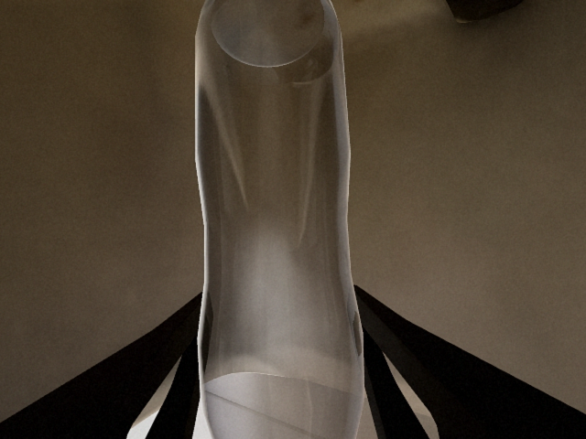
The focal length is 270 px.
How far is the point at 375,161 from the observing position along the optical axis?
0.689 feet

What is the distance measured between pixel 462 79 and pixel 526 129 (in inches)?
1.95

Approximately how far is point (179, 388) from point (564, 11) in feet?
0.893

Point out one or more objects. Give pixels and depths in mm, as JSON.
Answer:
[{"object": "clear bottle", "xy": [271, 283], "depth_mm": 77}]

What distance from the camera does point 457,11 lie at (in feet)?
0.555

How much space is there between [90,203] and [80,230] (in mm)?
13

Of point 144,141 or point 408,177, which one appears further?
point 408,177

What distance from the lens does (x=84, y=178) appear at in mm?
117

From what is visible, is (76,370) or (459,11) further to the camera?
(459,11)

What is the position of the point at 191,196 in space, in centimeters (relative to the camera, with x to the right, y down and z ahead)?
(-6.7, -1.5, 17.5)

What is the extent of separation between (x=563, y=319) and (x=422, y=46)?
0.194 m

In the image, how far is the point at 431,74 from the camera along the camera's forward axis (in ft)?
0.637

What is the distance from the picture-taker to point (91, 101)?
0.118m

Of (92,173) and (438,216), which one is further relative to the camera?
(438,216)

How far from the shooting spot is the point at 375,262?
0.211 m

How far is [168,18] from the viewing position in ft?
0.503

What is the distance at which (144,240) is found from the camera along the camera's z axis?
0.145 m

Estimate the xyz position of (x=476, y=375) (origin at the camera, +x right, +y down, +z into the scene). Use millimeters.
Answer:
(36, 31, 56)
